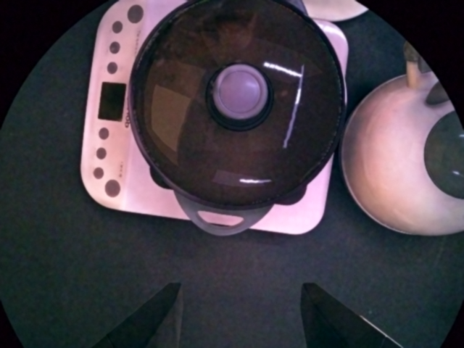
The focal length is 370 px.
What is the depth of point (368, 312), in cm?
30.4
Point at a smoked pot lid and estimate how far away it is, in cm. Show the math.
Position in the image: (225, 121)
Endpoints: (127, 105), (346, 105)
Apparent size = 346 - 127 = 219 px
Real size ≈ 11.8 cm
Depth = focal length × real size / apparent size = 370 × 11.8 / 219 = 19.9 cm
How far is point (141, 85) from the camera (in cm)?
19.5
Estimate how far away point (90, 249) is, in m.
0.30
